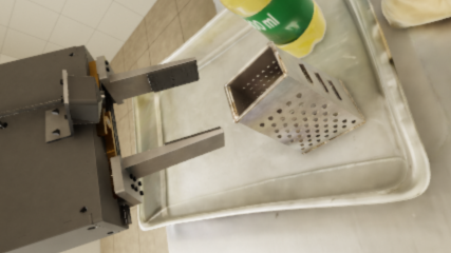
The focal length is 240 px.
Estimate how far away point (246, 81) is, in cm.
23.5
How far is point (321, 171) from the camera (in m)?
0.310
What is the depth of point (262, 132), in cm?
24.6
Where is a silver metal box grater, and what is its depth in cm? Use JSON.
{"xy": [285, 86], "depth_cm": 19.4}
